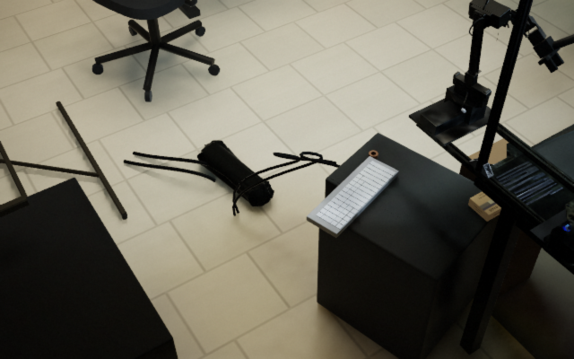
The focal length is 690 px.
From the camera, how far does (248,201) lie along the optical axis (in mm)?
2806

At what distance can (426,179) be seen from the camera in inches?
88.37

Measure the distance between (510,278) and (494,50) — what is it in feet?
5.095

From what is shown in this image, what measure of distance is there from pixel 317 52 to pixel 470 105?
1.747 meters

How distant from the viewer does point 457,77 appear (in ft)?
6.488

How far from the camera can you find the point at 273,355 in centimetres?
236.8

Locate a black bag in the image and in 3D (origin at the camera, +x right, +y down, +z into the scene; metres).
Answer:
(229, 173), at (-0.240, -0.024, 2.876)

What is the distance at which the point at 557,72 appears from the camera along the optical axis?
3464 millimetres

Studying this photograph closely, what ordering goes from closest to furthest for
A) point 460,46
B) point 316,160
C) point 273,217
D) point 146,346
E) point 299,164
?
1. point 146,346
2. point 316,160
3. point 273,217
4. point 299,164
5. point 460,46

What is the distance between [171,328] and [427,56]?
197.1cm

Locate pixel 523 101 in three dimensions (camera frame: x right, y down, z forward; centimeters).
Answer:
(112.8, -37.0, 330.5)

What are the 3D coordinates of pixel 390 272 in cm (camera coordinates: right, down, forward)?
(31.2, 28.0, 208.8)

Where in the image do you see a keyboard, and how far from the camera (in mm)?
(365, 182), 2206 mm

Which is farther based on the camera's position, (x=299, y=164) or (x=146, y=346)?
(x=299, y=164)

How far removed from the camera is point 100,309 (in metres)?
2.106

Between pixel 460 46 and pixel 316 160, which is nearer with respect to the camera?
pixel 316 160

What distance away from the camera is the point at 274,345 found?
2.397m

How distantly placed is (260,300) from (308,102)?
3.774ft

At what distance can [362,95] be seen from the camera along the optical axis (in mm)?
3355
